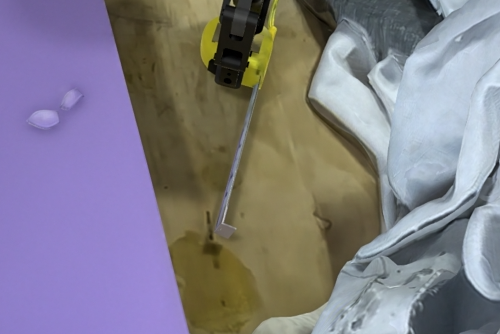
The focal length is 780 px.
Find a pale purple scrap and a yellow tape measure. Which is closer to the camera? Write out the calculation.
Pale purple scrap: pixel (40, 120), depth ≈ 42.0 cm
Yellow tape measure: pixel (259, 46), depth ≈ 64.4 cm
Comparison: 42.0 < 64.4
Closer to the camera: pale purple scrap
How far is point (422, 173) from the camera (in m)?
0.517
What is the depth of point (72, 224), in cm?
39.1
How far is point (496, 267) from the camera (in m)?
0.364
